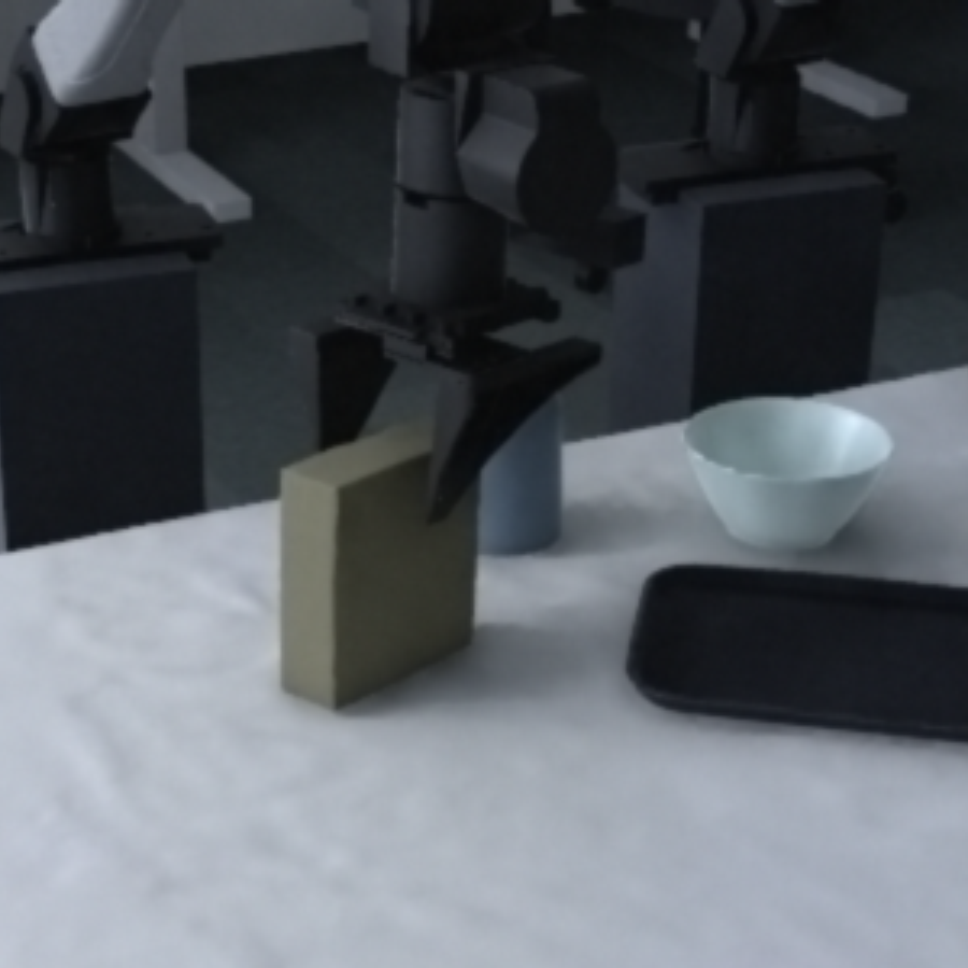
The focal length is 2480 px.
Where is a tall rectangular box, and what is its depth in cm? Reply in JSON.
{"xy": [353, 637], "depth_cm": 125.6}
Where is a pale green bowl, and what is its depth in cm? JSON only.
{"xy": [740, 456], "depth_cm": 146.2}
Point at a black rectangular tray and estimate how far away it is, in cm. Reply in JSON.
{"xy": [685, 640], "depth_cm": 131.6}
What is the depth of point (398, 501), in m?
1.248
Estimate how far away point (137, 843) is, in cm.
116.6
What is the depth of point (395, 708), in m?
1.270
